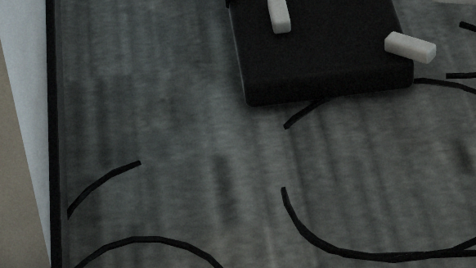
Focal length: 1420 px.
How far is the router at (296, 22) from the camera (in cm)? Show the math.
Physical size ≈ 15.0 cm
Edge pixels: (232, 30), (395, 10)
Size in the image = √((395 - 232)² + (30 - 10)²) = 164 px
Depth = focal length · physical size / size in the image = 1420 · 15.0 / 164 = 129.9 cm
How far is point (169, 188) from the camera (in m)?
1.186
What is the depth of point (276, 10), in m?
1.284
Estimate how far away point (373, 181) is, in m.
1.166
